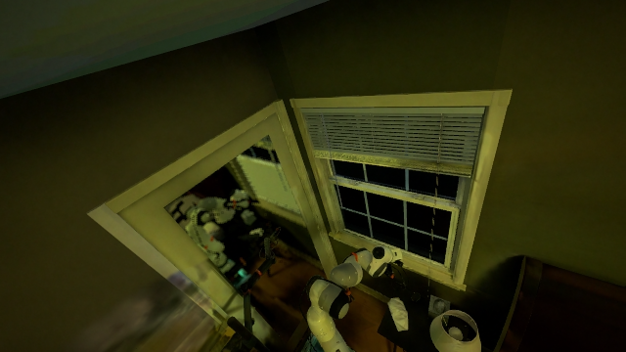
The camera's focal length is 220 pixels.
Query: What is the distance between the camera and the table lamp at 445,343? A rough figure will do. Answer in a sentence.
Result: Looking through the camera, the table lamp at 445,343 is about 110 cm away.
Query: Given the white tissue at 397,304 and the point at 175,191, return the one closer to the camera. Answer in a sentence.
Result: Of the white tissue at 397,304 and the point at 175,191, nearest the camera position is the point at 175,191.
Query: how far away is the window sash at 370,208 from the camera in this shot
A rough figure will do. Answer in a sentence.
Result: The window sash at 370,208 appears at a camera distance of 159 cm.
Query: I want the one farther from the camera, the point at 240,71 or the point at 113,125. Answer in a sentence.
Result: Of the point at 240,71 and the point at 113,125, the one farther from the camera is the point at 240,71.
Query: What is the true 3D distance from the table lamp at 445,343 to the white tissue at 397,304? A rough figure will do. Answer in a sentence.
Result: As the crow flies, the table lamp at 445,343 to the white tissue at 397,304 is 49 cm.
